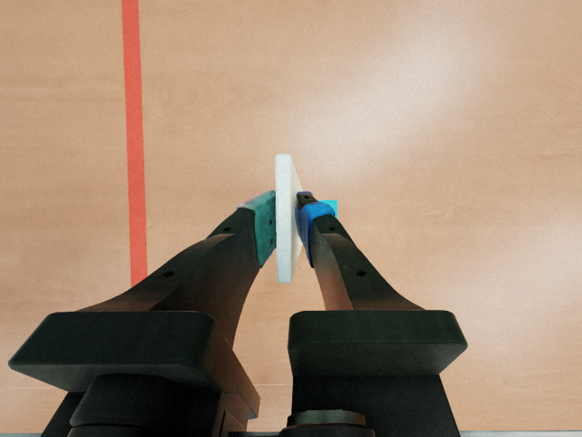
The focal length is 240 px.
Of the white card at (291, 249) and the surface at (50, 402), the shallower in depth is the white card at (291, 249).
The surface at (31, 403) appears at a camera distance of 0.322 metres.
Measured from the camera, the farther of the surface at (196, 9) and the surface at (457, 251) is the surface at (196, 9).
Along the camera's viewing axis, the surface at (5, 70) is 0.327 metres out.
The distance between the camera and the surface at (561, 237) comes out to 0.238 metres.
From the look of it, the surface at (50, 84) is 0.319 metres from the camera.
The actual distance between the surface at (196, 9) and the white card at (291, 249) is close to 0.340 metres.
